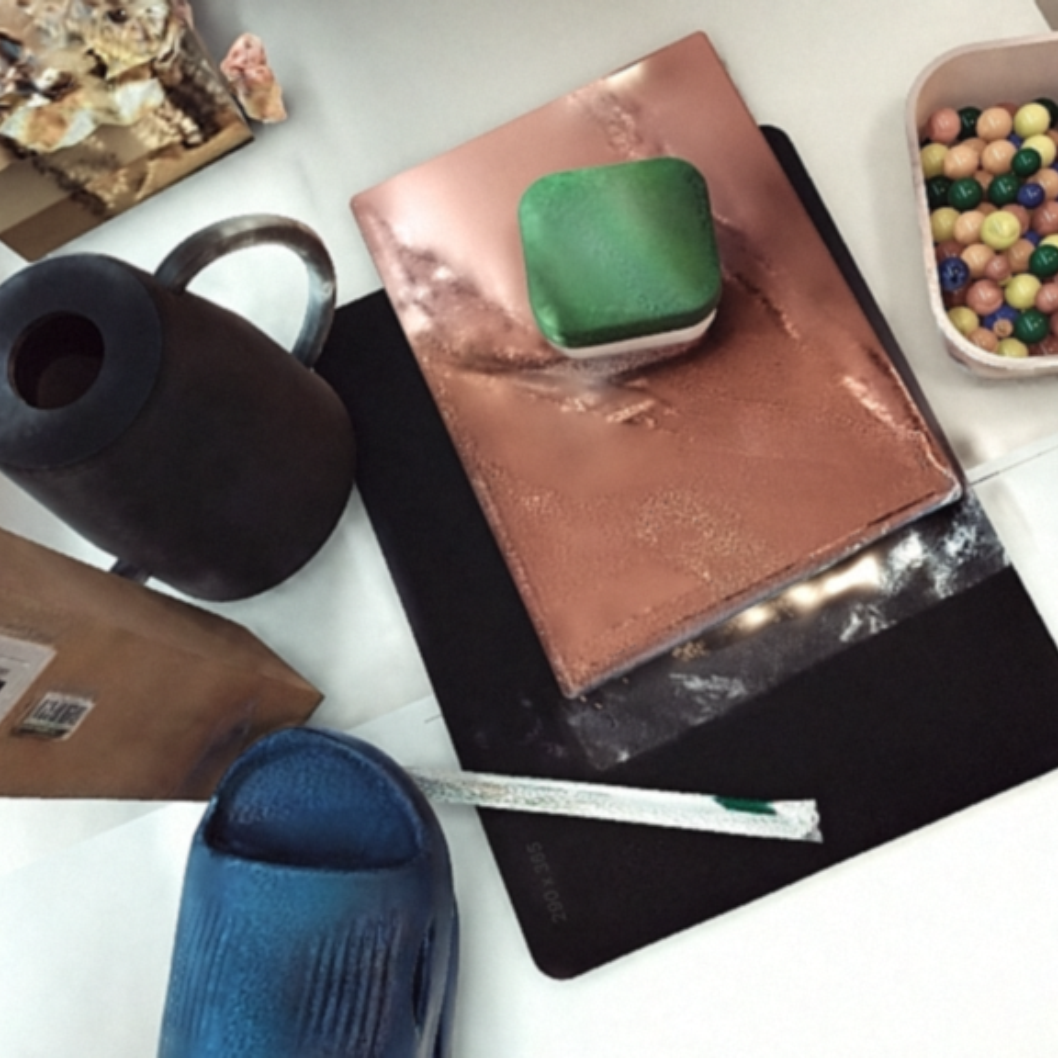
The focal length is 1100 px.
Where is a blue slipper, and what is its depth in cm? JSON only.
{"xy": [280, 849], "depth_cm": 47.9}
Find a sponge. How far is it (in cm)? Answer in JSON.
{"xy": [629, 241], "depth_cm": 53.3}
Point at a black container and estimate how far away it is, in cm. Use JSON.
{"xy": [79, 364], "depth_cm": 51.1}
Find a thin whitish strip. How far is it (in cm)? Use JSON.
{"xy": [463, 785], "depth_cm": 52.8}
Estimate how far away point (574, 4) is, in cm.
63.6
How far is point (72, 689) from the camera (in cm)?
36.7
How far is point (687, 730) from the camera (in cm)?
53.3
